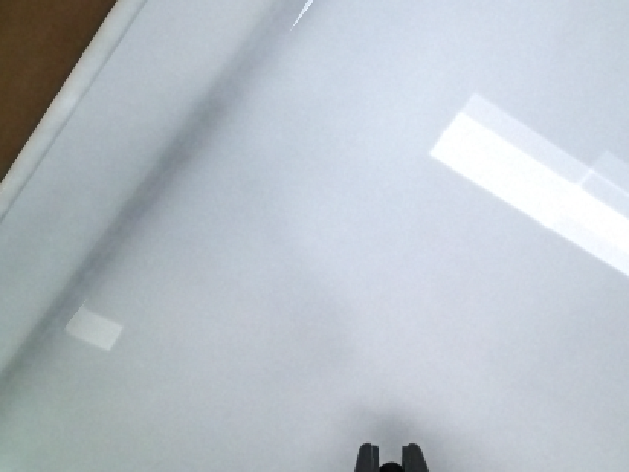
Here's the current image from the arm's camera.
The spot at pixel (136, 388) — depth in centimeters? Return JSON. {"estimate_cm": 13.1}
The spot at pixel (66, 135) — depth in centimeters? Return JSON. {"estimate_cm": 7.4}
The spot at pixel (180, 313) — depth in centimeters? Return JSON. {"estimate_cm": 12.2}
The spot at pixel (40, 420) — depth in centimeters? Return JSON. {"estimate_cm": 13.6}
The spot at pixel (452, 75) — depth in centimeters? Return JSON. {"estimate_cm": 9.8}
The spot at pixel (422, 416) — depth in centimeters? Return JSON. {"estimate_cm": 13.2}
